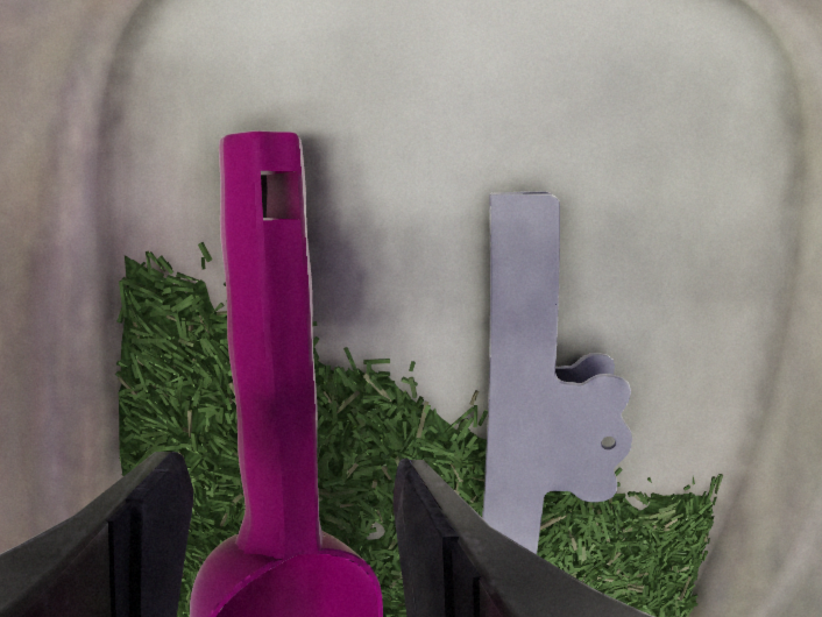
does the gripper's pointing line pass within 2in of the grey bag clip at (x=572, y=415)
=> no
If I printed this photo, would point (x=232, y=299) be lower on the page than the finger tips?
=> No.
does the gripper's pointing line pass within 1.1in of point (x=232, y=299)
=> yes
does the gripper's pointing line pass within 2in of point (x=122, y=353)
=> no
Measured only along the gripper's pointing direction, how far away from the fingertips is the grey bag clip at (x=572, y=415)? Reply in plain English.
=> 1.4in along the approach axis.
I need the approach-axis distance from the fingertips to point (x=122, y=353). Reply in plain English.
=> Roughly 2.3in ahead of the tips.
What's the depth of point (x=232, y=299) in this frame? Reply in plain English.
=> 6.0in from the camera.
